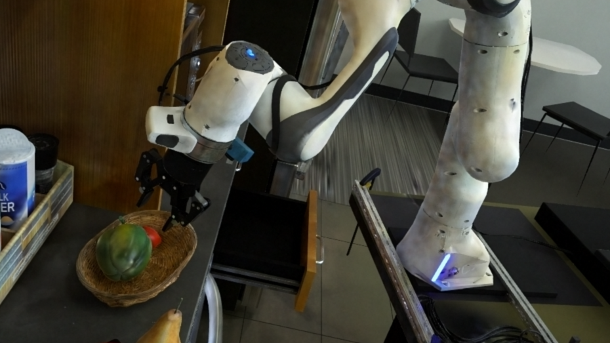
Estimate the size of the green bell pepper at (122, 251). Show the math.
True size ~ 9.1 cm
Edges: (103, 272), (144, 229)
Size in pixels = sqrt((144 - 103)**2 + (272 - 229)**2) = 59 px
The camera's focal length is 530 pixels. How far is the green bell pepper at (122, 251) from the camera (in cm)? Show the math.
Depth = focal length * true size / size in pixels = 530 * 9.1 / 59 = 81.7 cm
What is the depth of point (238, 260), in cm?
109.1
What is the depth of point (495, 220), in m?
1.453
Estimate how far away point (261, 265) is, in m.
1.092
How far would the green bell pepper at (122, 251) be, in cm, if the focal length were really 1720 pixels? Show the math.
Depth = focal length * true size / size in pixels = 1720 * 9.1 / 59 = 265.3 cm
